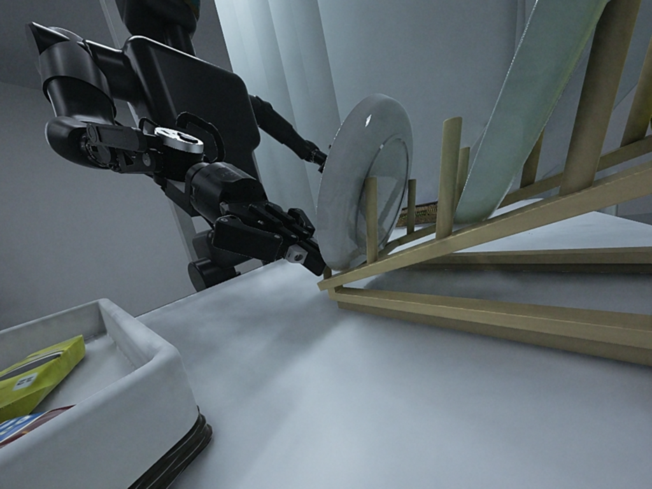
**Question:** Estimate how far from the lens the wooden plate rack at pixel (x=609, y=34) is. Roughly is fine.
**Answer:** 7 centimetres

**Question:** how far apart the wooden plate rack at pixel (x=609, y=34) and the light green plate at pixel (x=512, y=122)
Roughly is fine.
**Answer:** 4 centimetres

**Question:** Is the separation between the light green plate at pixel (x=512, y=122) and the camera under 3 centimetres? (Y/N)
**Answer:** N

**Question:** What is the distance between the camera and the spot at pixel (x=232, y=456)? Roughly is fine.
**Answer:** 9 centimetres

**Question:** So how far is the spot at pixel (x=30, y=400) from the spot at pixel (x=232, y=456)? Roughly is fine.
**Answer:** 17 centimetres

